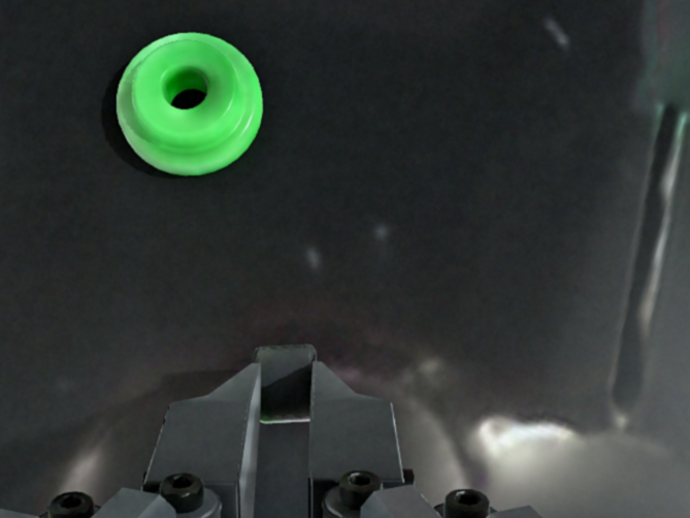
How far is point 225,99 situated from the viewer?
219 millimetres

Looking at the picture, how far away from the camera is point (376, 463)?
0.447ft

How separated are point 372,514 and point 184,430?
0.138 feet

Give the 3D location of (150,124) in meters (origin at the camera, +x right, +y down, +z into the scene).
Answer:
(-0.042, -0.029, 0.217)

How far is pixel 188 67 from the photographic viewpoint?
0.222m

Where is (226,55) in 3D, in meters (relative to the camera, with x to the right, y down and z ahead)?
(-0.027, -0.046, 0.228)

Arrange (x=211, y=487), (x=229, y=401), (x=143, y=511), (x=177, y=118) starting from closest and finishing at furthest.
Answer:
(x=143, y=511) → (x=211, y=487) → (x=229, y=401) → (x=177, y=118)

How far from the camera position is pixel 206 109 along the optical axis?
0.218 metres

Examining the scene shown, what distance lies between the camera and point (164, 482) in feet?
0.401

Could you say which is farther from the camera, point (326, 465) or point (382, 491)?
point (326, 465)

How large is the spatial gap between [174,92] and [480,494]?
5.51 inches

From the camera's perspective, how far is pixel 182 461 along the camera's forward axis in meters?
0.136

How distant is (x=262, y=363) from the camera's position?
7.42 inches

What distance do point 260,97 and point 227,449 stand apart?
0.108 metres

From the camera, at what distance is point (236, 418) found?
0.491 ft

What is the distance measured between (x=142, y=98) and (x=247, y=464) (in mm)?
102

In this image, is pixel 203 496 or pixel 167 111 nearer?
pixel 203 496
